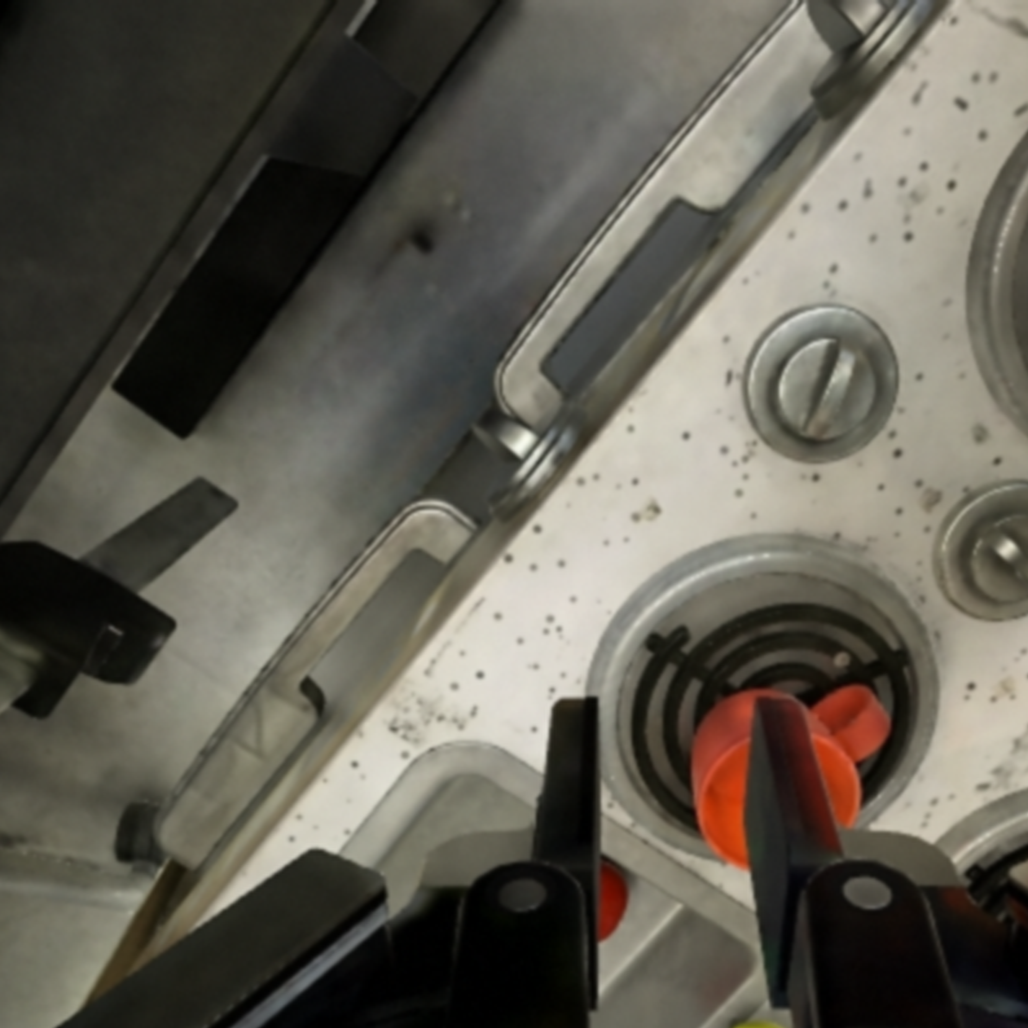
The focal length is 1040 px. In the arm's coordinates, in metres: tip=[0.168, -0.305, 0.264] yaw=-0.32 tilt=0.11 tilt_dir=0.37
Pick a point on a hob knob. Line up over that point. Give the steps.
Hob knob: at (819, 389)
Going straight down, the gripper lands at: (600, 437)
Error right in the image: about 0.071 m
Error up in the image: about 0.017 m
Image right, in the arm's axes = (cos(yaw), sin(yaw)) = (cos(-0.32), sin(-0.32)) = (0.949, -0.315)
Image up, in the arm's axes = (-sin(yaw), cos(yaw)) = (0.315, 0.949)
Move = error right * image right + error up * image up = 0.071 * (0.949, -0.315) + 0.017 * (0.315, 0.949) = (0.073, -0.006) m
Goal = tip + move = (0.168, -0.305) + (0.073, -0.006) = (0.241, -0.311) m
Length of the move = sqrt(0.073^2 + (-0.006)^2) = 0.073 m
Lined up already (within 0.02 m)? 0.073 >= 0.02, so no
